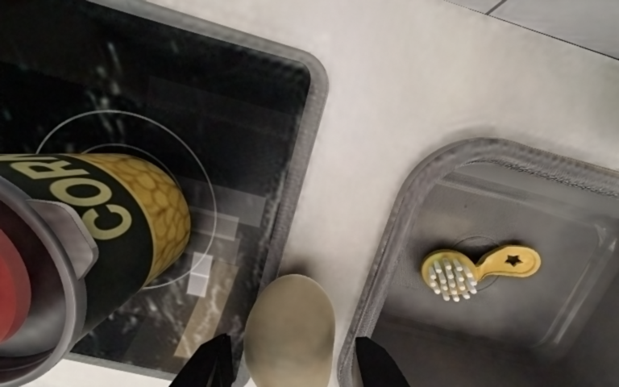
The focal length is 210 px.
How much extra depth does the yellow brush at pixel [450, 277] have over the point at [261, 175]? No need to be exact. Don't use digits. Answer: six centimetres
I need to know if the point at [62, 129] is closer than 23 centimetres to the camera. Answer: yes
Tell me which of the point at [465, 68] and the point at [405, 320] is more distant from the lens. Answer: the point at [405, 320]
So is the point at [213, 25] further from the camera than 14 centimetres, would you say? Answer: no
